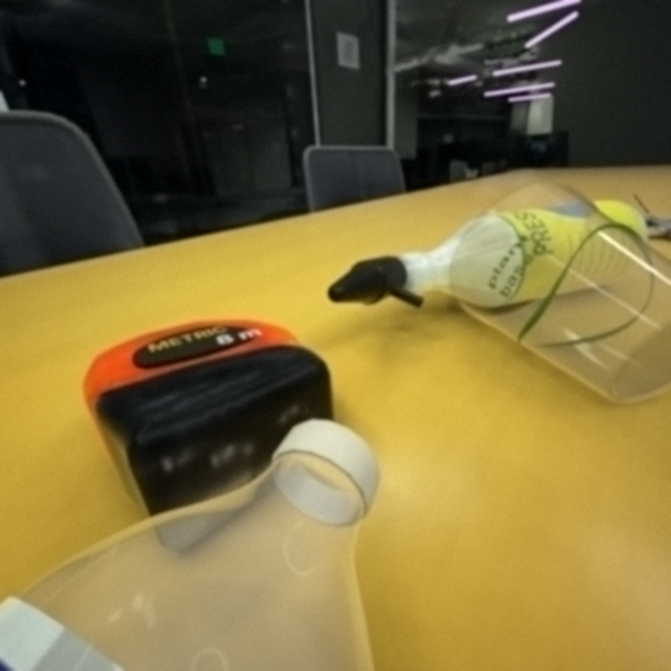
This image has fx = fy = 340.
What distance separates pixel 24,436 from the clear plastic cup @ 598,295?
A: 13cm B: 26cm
B

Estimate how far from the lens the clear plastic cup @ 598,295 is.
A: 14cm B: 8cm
A

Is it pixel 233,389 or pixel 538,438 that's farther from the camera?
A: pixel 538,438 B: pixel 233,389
A

